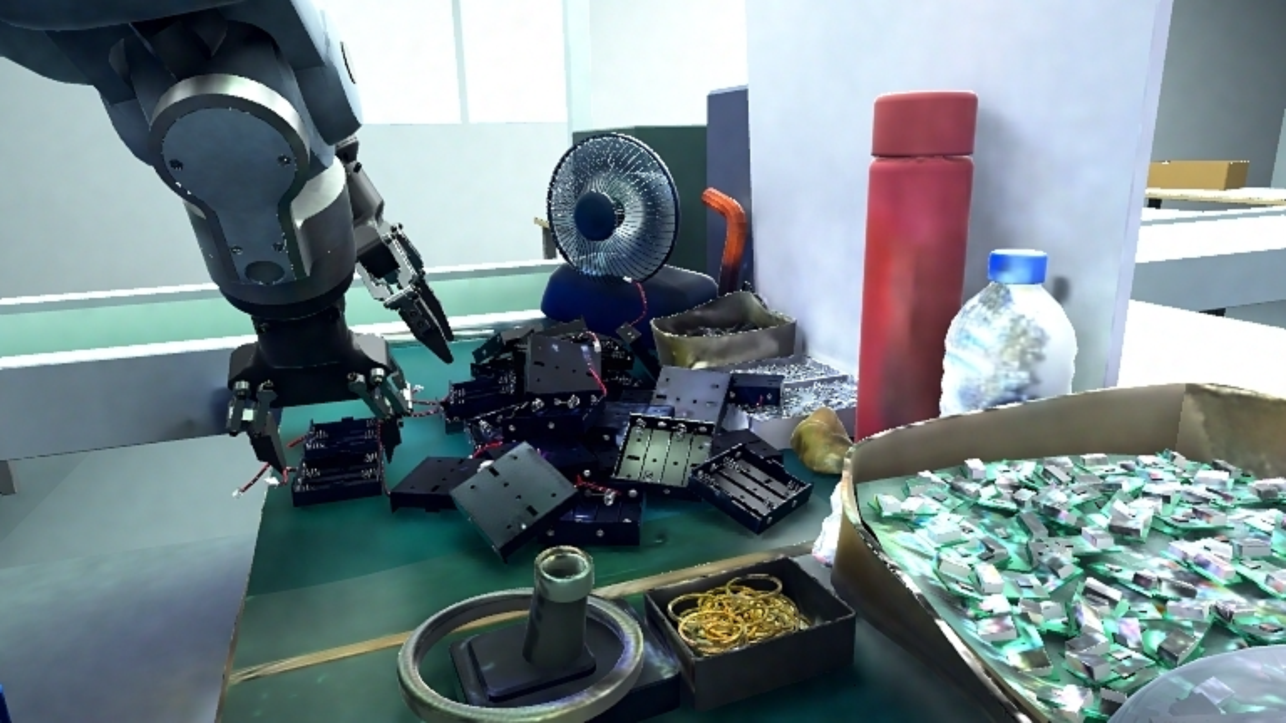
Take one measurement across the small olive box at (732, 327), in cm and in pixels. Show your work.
Real size ≈ 14.6 cm
Edge pixels: (654, 338), (796, 319)
Size in pixels = √((796 − 654)² + (338 − 319)²) = 143 px
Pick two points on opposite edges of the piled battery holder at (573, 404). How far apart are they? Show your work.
Real size ≈ 8.7 cm
Edge pixels: (504, 437), (605, 393)
Size in pixels = √((605 − 504)² + (437 − 393)²) = 110 px
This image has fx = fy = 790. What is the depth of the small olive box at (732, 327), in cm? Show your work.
Depth = focal length × real size / size in pixels = 790 × 14.6 / 143 = 80.7 cm
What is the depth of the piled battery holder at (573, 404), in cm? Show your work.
Depth = focal length × real size / size in pixels = 790 × 8.7 / 110 = 62.5 cm
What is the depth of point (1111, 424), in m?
0.455
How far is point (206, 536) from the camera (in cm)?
205.0
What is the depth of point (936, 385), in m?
0.551
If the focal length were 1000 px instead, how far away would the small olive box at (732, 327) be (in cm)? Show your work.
Depth = focal length × real size / size in pixels = 1000 × 14.6 / 143 = 102.1 cm
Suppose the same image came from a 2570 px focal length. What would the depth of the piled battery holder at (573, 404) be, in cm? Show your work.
Depth = focal length × real size / size in pixels = 2570 × 8.7 / 110 = 203.3 cm
